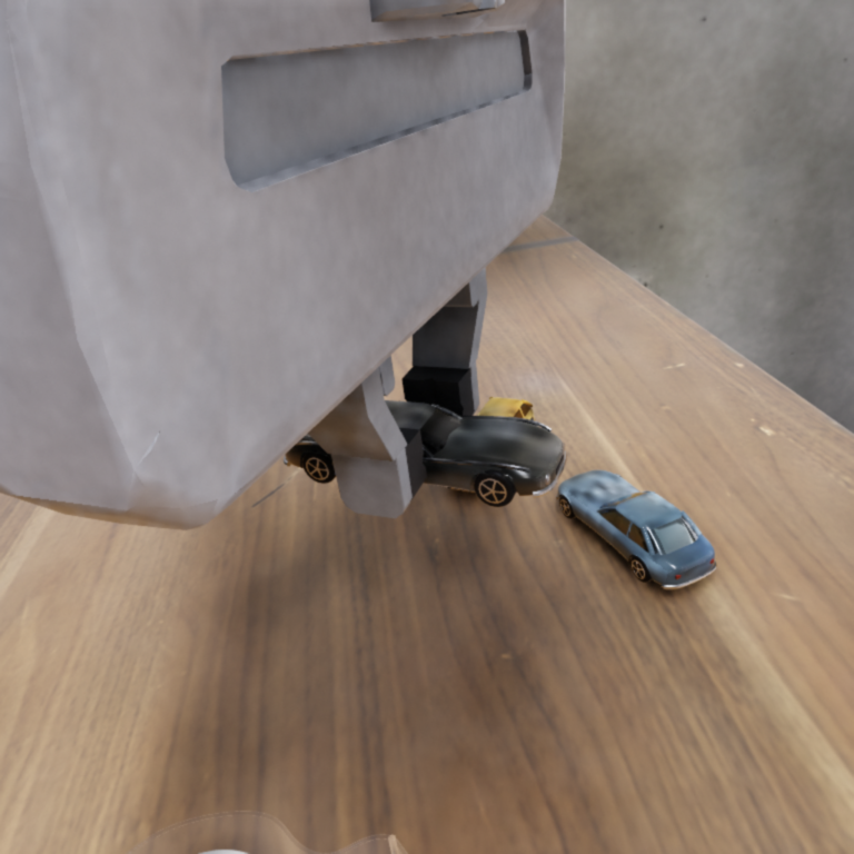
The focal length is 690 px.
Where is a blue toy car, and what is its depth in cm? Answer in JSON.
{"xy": [653, 520], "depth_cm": 25.2}
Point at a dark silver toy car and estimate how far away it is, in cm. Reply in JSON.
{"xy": [485, 467], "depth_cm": 17.0}
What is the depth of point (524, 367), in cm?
43.4
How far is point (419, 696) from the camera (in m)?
0.221
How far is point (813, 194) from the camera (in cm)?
92.5
